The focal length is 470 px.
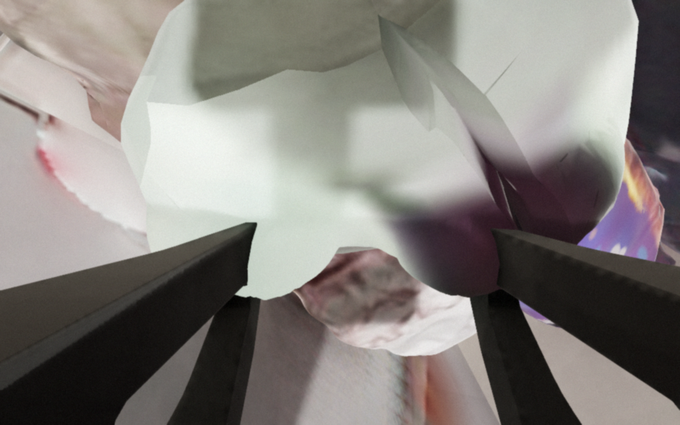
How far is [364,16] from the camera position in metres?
0.076

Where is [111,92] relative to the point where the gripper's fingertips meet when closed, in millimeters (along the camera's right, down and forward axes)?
(-96, -56, 85)

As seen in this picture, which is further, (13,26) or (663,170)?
(663,170)

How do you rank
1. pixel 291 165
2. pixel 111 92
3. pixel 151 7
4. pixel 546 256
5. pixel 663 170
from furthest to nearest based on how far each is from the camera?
1. pixel 663 170
2. pixel 111 92
3. pixel 151 7
4. pixel 291 165
5. pixel 546 256

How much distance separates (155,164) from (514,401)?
0.078 m

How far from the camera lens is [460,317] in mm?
275

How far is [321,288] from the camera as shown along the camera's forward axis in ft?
0.809

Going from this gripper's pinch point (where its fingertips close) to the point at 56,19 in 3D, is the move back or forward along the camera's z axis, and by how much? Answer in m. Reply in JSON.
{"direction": "forward", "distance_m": 0.052}

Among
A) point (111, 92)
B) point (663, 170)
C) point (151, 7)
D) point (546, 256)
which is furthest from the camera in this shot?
point (663, 170)

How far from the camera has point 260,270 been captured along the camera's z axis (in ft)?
0.279

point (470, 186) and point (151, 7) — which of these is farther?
point (151, 7)

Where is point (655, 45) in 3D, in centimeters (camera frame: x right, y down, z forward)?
(14.1, -7.4, 20.7)

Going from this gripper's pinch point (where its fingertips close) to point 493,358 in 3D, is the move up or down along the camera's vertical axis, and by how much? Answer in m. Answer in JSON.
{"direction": "down", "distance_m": 0.019}

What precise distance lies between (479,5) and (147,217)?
7.8 centimetres

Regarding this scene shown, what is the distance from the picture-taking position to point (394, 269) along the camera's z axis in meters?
0.235

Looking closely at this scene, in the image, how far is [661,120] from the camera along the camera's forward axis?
23.1cm

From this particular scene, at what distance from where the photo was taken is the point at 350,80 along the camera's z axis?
7.6cm

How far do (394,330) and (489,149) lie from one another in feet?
0.584

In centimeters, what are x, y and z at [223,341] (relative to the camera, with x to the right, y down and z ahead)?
(-2.1, 2.3, 8.2)

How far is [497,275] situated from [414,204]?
0.78 inches

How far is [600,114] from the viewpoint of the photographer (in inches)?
3.61

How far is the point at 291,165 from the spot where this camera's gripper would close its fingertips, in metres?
0.026

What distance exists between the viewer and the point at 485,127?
0.088 meters

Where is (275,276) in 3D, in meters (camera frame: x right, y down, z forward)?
(-0.012, 0.012, 0.085)

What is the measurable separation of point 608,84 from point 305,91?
0.201ft
